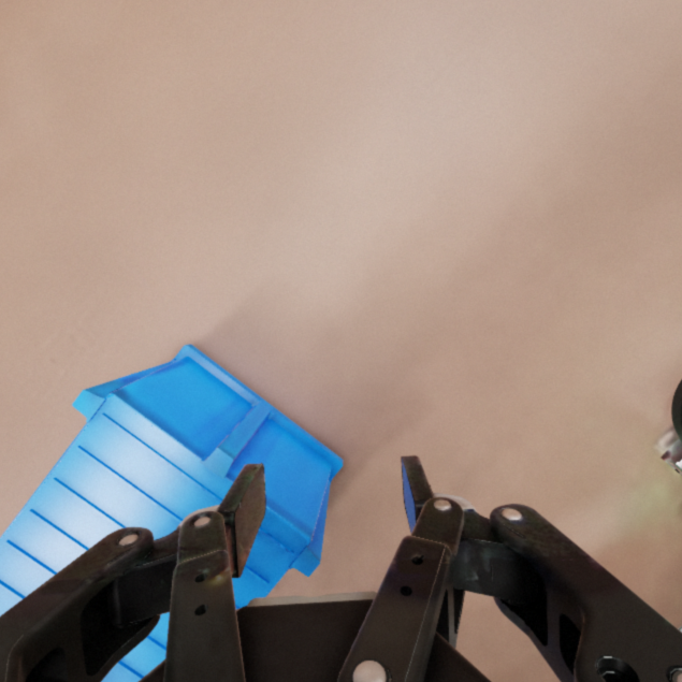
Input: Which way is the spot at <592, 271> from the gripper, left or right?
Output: right
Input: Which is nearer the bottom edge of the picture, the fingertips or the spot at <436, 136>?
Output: the fingertips
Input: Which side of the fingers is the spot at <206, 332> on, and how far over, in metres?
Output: left by 0.175 metres
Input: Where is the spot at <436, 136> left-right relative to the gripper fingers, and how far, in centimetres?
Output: right by 10.5 centimetres
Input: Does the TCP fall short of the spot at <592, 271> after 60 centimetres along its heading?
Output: no
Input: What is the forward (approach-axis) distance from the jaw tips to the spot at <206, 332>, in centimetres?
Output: 29.4 centimetres
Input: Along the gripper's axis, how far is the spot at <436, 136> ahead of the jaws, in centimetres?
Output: 29.5 centimetres
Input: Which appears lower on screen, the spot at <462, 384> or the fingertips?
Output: the fingertips
